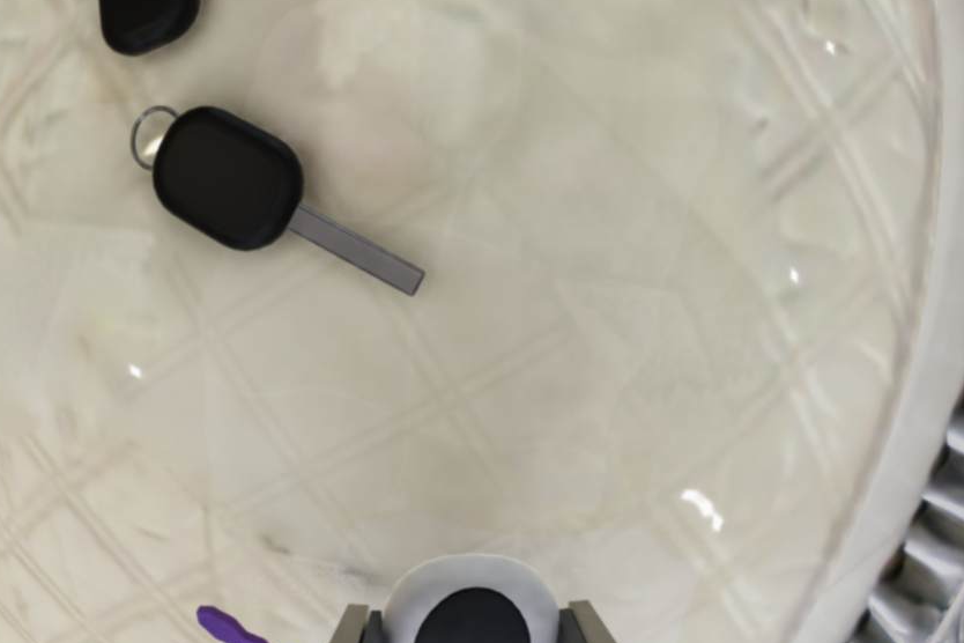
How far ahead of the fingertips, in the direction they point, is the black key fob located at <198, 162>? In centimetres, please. Around 0.6 cm
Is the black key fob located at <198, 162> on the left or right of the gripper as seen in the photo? Left
